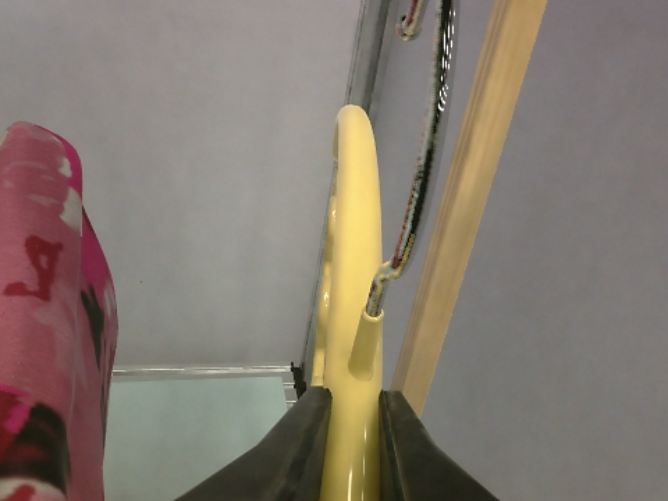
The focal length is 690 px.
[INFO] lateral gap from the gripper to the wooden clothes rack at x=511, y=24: right: 2 in
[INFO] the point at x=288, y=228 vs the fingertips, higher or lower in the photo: higher
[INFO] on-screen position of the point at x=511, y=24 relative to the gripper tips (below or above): above
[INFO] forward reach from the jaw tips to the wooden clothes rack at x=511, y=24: 5 in
